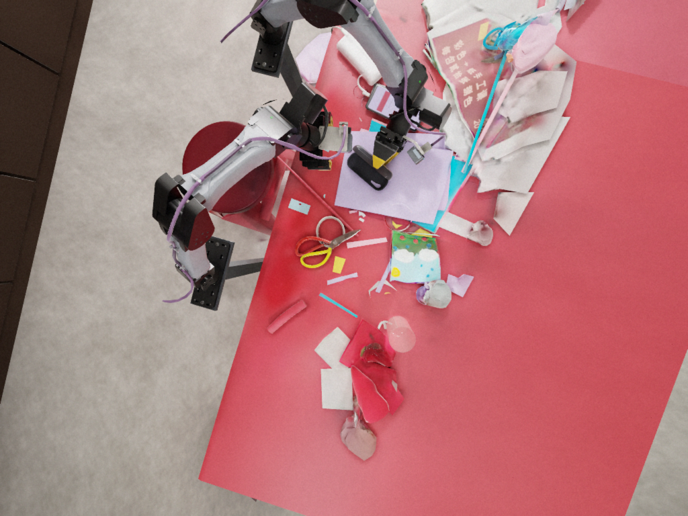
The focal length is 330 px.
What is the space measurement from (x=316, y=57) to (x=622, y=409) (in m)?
1.825

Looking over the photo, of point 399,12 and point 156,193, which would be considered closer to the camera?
point 156,193

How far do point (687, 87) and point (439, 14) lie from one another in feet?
2.255

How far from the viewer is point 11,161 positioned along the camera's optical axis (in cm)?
155.1

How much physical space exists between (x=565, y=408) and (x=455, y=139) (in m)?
0.815

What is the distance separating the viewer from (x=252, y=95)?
5.559ft

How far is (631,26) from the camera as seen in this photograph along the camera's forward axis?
0.889 m

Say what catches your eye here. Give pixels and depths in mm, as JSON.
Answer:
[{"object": "black glasses case", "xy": [363, 161], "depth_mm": 938}, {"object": "white paper sheet", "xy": [533, 156], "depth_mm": 904}, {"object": "pink oval-headed stick", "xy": [541, 27], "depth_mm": 805}, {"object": "folded red sheet", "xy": [379, 394], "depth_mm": 944}]

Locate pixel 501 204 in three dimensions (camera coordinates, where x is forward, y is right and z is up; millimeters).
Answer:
(924, 439, 149)

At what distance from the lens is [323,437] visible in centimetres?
98.5

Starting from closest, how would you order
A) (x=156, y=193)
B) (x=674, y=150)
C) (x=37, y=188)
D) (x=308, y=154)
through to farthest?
(x=156, y=193) → (x=308, y=154) → (x=674, y=150) → (x=37, y=188)

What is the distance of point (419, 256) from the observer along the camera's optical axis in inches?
36.79

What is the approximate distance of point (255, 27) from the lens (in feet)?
2.790

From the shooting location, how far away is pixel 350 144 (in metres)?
0.773

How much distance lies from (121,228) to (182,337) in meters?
0.666

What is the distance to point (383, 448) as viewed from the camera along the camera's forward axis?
3.193 feet

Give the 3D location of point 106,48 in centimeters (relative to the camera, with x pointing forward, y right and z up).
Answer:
(174.0, -124.6, 110.2)

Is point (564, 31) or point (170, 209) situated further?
point (564, 31)
